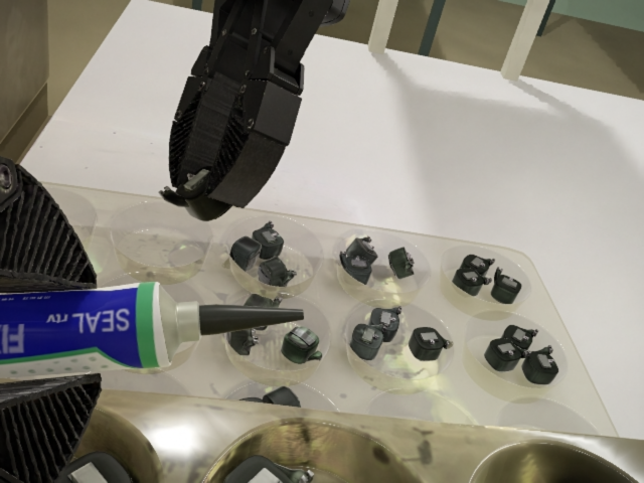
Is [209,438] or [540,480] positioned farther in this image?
[540,480]

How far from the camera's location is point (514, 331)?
0.712 meters

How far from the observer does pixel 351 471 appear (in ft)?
1.089

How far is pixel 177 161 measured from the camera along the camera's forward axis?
1.369 ft

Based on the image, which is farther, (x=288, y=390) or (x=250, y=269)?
(x=250, y=269)

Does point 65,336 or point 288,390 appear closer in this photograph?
point 65,336

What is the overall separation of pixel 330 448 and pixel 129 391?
98 mm

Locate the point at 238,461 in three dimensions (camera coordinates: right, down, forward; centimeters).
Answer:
(-3.8, 10.0, 31.3)

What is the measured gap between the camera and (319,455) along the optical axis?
0.333m

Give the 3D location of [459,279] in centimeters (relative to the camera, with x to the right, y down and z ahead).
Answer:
(15.3, 4.2, 76.7)

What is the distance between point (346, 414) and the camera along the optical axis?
33.0cm

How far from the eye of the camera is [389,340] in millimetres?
681

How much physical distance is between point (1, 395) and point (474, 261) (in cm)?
69.0

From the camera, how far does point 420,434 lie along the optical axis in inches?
12.95

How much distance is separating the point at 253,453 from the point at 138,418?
0.055m

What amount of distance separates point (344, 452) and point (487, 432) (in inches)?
2.81

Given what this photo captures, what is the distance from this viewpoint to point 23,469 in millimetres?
144
